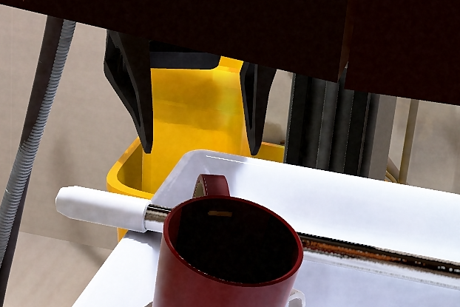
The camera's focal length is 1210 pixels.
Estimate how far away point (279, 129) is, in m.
2.347
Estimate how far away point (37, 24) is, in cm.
240.9
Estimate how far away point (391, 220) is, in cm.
97.3
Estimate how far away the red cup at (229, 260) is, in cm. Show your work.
Actual span ≈ 7.1 cm
Opposite edges: (159, 251), (298, 270)
Span in pixels = sqrt((298 - 159)^2 + (270 - 251)^2) = 140 px
Distance from the camera = focal length * actual span / span in pixels = 1210 * 7.1 / 140 = 61.4 cm
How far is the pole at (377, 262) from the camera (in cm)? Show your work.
Actual span ≈ 1.9 cm
Opposite edges: (375, 274), (380, 247)
Span in pixels = sqrt((380 - 375)^2 + (274 - 247)^2) = 27 px
Distance from the camera = focal length * actual span / span in pixels = 1210 * 1.9 / 27 = 85.1 cm
